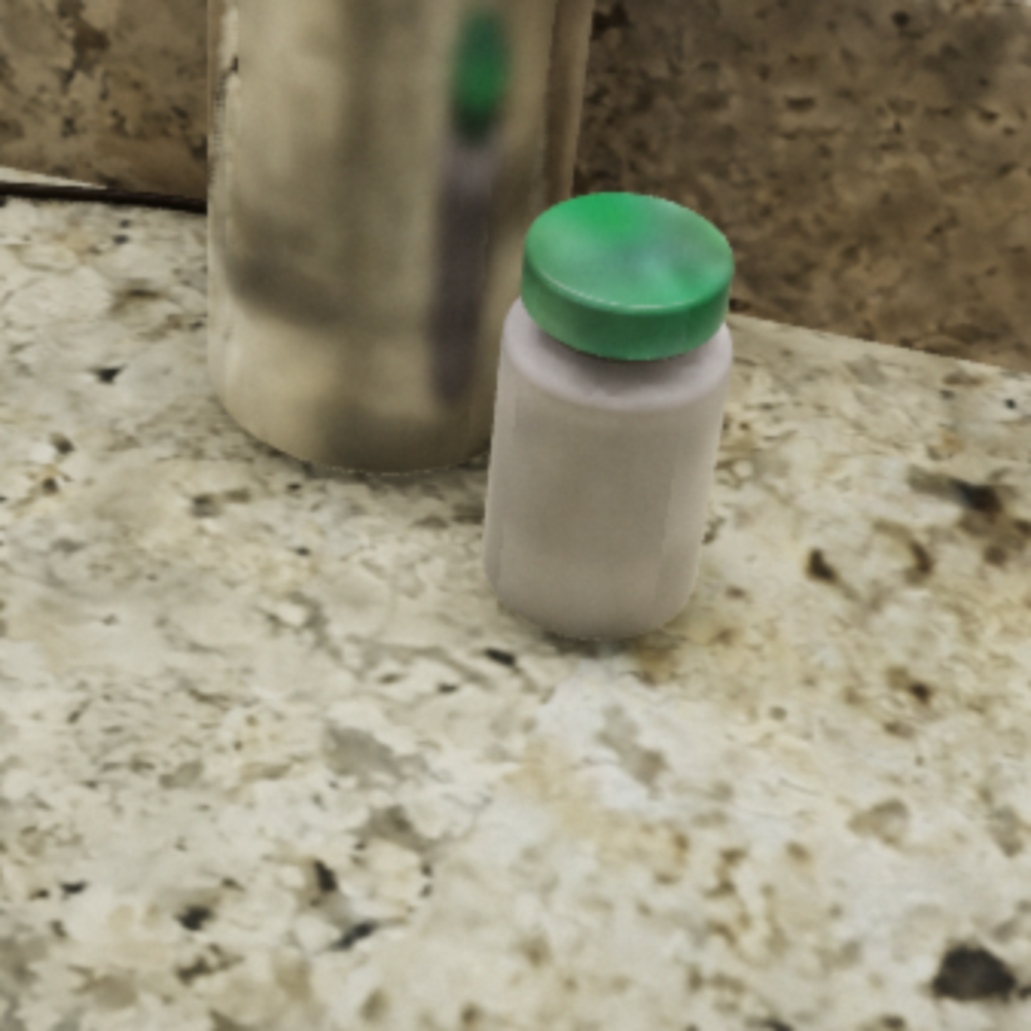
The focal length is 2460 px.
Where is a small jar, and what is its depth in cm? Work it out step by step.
Pixel: (574, 465)
Edge pixels: (491, 460), (710, 489)
Size in pixels = sqrt((710 - 491)^2 + (489 - 460)^2) = 221 px
True size ≈ 4.6 cm
Distance = focal length * true size / size in pixels = 2460 * 4.6 / 221 = 51.2 cm
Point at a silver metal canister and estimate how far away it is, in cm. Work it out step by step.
Pixel: (364, 135)
Edge pixels: (207, 114), (578, 114)
Size in pixels = 578 - 207 = 371 px
True size ≈ 8.1 cm
Distance = focal length * true size / size in pixels = 2460 * 8.1 / 371 = 53.7 cm
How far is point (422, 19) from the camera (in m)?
0.493
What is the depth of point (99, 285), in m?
0.620
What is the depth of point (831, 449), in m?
0.587
